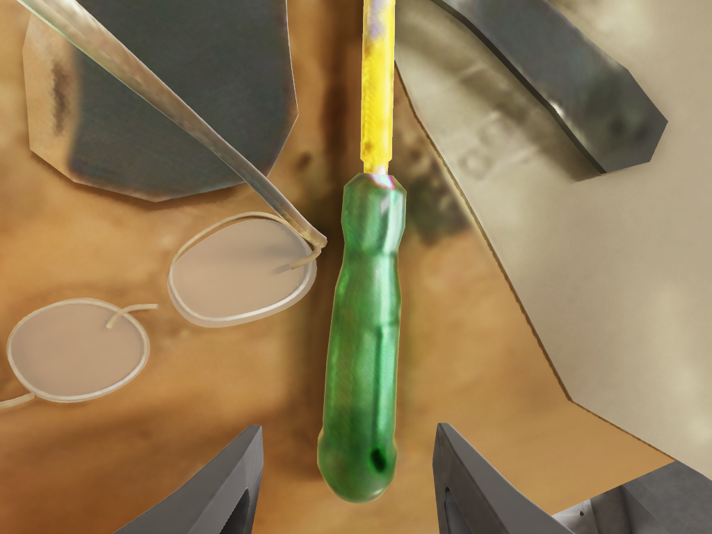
Work out how far the eyeglasses seen at (275,268) is from the dark metal bracket seen at (546,65). Give it in millimeters. 115
How far into the scene is the green screwdriver seen at (361,384), counting from the camera? Give it in millimeters. 136
How far does the dark metal bracket seen at (546,65) lie from the point of view of this shot? Give it in millimeters. 137
Would the point at (273,115) be farther from the viewpoint than the point at (574,147)? No
From the green screwdriver seen at (361,384), how far is the point at (211,144)? Give it in millimeters. 92
Is the eyeglasses seen at (275,268) at less than 100 millimetres from the camera? No
Please report the distance between the lens and the point at (443,28). Give it in millimeters. 150
How far back from the lens is the point at (666,243)? Give it in millimeters. 158
